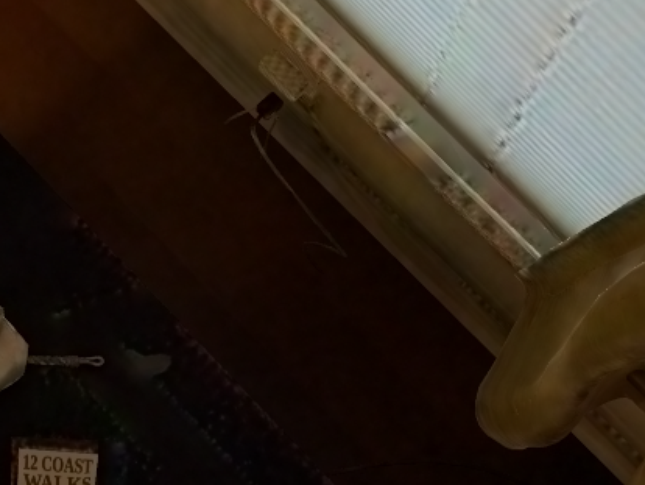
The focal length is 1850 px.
[request] the depth at point (109, 46)?
[reply] About 9.6ft
[request] How do point (70, 169) and point (3, 336) compare, which is closer to the camera?
[reply] Point (3, 336)
[request] If I'm looking through this camera, how far away is point (466, 431)?
[reply] About 9.3ft
[request] For this image, determine the depth of point (248, 134).
[reply] About 9.6ft
[request] how far point (466, 431) from point (109, 46)
[reply] About 2.7ft
[request] Which is nearer to the camera, would you say: point (374, 476) or point (66, 322)?
[reply] Point (66, 322)
